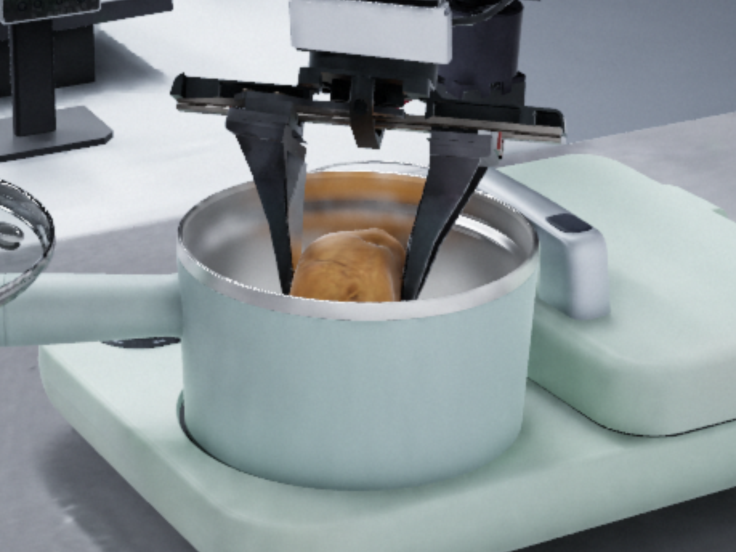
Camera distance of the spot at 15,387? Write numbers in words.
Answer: one thousand one hundred fifty-five millimetres
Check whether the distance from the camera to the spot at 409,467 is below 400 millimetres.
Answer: no
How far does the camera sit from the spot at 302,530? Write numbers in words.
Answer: nine hundred thirteen millimetres
